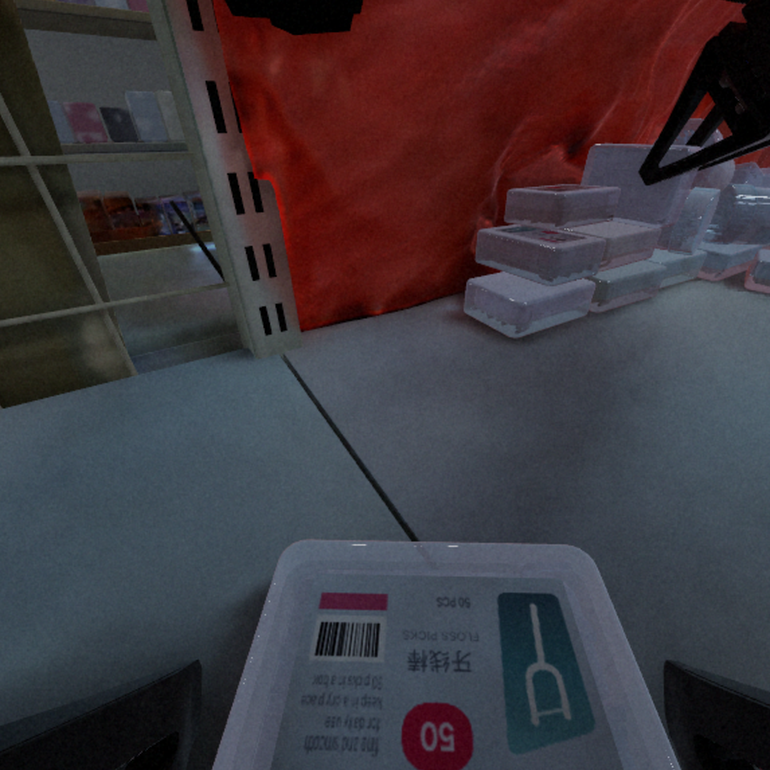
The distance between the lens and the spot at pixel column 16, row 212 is 7 inches.
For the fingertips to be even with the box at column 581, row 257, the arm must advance 7 inches.
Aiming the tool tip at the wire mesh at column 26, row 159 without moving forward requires 6 inches to the left and 6 inches up.
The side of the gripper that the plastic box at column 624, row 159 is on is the right.
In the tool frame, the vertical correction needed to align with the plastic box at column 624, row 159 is 10 inches up.
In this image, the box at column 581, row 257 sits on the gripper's right.
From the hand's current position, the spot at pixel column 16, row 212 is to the left.
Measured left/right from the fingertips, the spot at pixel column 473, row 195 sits 2 inches to the right.
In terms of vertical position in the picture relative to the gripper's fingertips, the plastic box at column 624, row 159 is further up.
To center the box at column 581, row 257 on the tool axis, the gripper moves 5 inches to the right and 6 inches up.
